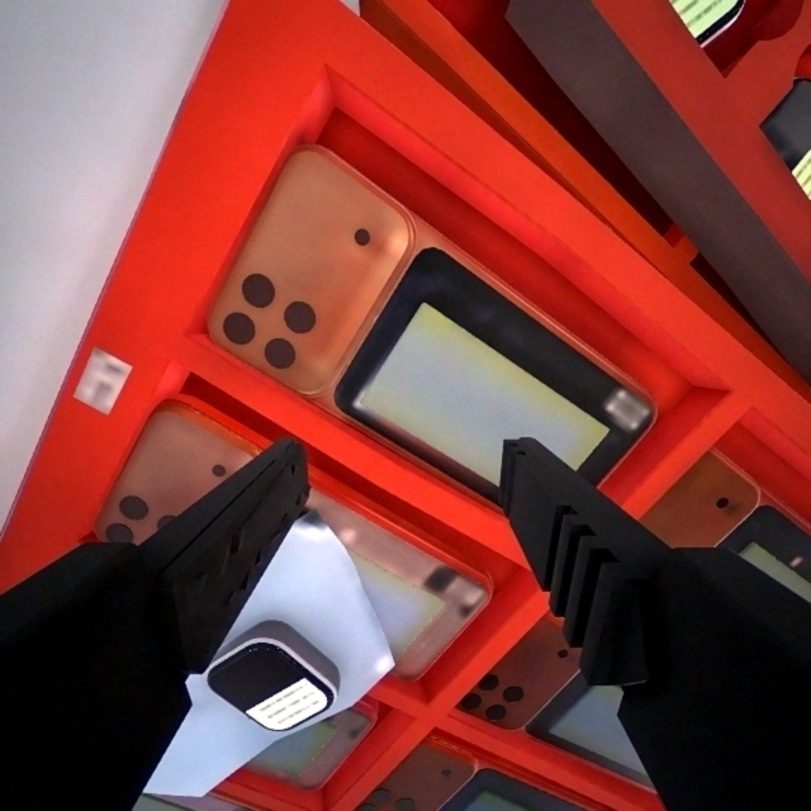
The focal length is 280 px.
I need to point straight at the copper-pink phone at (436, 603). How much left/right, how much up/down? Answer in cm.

Right by 1.3 cm / down by 9.2 cm.

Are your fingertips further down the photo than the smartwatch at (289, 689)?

No.

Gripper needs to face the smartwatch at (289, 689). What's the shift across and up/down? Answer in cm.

Left by 4.9 cm / down by 11.4 cm.

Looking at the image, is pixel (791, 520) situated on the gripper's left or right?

Right.

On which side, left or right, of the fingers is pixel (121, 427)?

Left.

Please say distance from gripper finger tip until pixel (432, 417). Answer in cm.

4.5 cm.

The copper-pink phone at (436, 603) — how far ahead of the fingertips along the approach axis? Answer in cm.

4.0 cm.

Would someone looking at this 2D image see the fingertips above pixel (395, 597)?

Yes.

